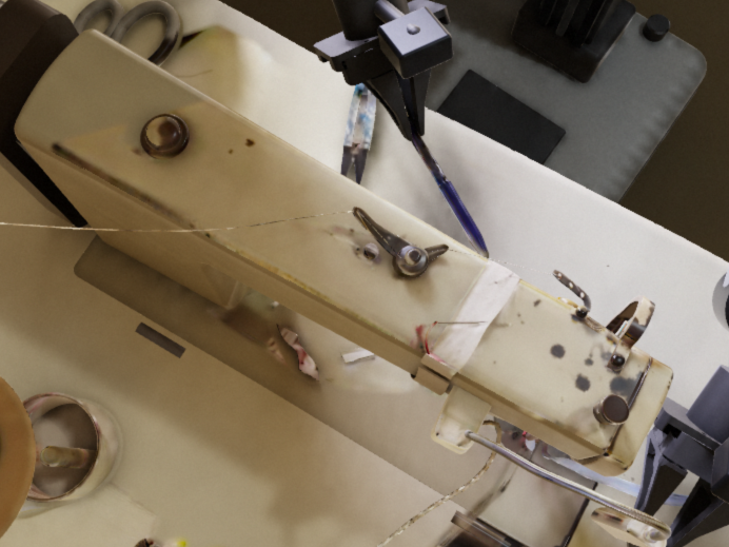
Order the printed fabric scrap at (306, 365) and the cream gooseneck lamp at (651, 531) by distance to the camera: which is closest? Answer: The cream gooseneck lamp
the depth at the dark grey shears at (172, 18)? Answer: About 76.9 centimeters
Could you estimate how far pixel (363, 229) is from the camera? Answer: About 49.9 centimeters
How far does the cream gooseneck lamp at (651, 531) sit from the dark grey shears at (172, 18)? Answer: About 59.7 centimeters
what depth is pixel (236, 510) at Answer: About 66.8 centimeters
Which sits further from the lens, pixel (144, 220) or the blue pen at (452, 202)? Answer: The blue pen at (452, 202)
